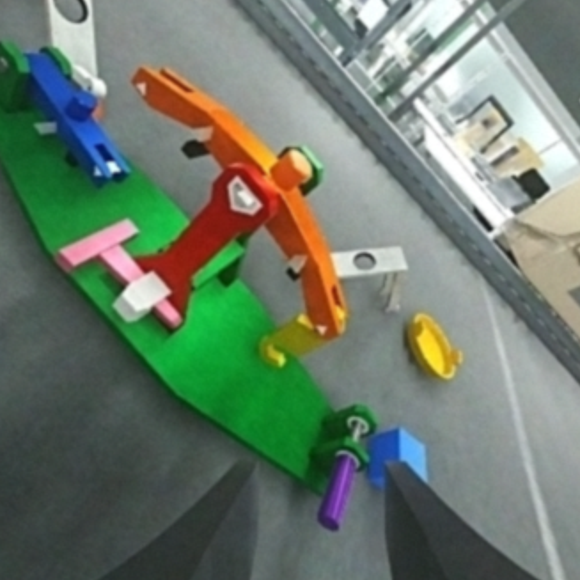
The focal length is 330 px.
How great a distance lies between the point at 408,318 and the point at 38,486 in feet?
1.422

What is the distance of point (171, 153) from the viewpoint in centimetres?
33.4

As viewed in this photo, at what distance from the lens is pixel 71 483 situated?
204 mm

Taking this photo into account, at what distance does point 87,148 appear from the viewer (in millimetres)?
228

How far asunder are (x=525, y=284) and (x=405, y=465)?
977mm

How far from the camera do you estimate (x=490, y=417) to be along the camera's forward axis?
529mm

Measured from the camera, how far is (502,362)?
2.206 ft

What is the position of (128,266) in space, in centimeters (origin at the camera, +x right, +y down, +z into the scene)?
(-9.5, -2.3, 21.9)

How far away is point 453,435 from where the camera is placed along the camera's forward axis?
0.443 m

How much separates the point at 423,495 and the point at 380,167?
0.788m

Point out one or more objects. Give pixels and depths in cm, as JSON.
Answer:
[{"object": "purple cylinder", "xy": [330, 501], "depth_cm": 23.7}, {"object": "pink t-shaped toy", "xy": [87, 252], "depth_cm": 20.4}]

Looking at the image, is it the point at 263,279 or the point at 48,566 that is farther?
the point at 263,279

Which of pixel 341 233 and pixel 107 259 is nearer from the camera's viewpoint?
pixel 107 259

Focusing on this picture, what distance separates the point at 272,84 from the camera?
567mm

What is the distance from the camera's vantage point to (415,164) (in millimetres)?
737

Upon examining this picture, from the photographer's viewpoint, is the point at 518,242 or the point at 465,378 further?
the point at 518,242

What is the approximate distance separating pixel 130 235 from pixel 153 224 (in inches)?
2.06

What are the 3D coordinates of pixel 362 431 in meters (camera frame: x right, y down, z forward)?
(0.063, 0.098, 0.283)
